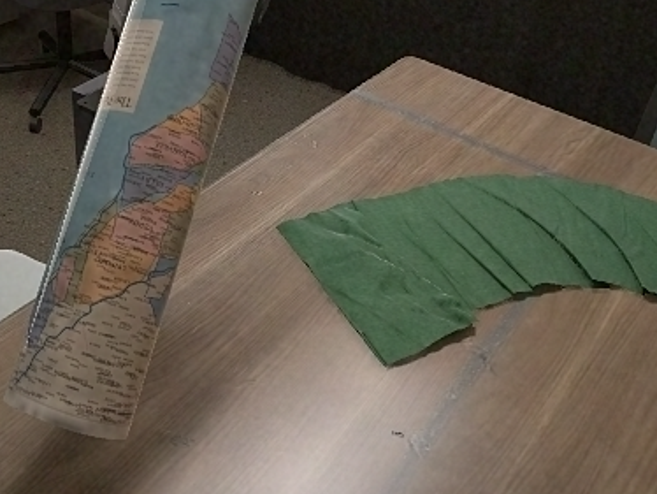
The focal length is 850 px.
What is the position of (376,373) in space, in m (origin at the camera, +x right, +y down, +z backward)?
(0.055, 0.143, -0.987)

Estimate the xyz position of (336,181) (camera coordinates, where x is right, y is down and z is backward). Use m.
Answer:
(0.012, -0.099, -1.280)

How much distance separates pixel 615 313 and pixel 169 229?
0.637 metres

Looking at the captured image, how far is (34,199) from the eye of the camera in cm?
255.0

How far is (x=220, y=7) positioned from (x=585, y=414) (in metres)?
0.598

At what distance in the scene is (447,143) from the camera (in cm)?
140.6

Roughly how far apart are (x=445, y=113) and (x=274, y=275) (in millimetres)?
545

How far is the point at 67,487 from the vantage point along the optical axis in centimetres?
82.6

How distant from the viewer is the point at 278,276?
1097 millimetres

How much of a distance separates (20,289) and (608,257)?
1.155 m

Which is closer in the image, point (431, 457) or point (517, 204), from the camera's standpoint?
point (431, 457)

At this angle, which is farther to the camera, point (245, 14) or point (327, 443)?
point (327, 443)

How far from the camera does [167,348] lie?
3.211 ft

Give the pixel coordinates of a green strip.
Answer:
[397,297]

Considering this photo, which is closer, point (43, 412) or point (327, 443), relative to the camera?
point (43, 412)

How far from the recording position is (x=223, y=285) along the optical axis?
3.518 ft

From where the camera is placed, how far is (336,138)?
137.9cm

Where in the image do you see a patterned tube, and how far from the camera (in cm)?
(143,129), 74.7 cm

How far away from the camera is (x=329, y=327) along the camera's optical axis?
1036 mm
